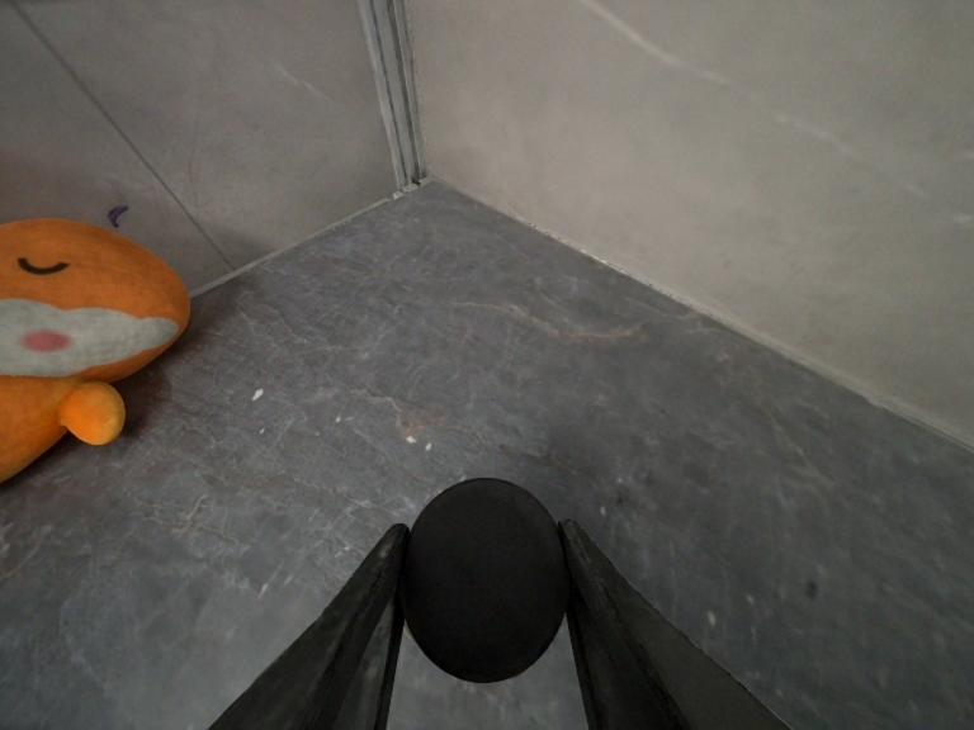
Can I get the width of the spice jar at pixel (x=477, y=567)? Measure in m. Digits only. 0.044
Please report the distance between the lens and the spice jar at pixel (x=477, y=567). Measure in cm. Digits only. 7.9
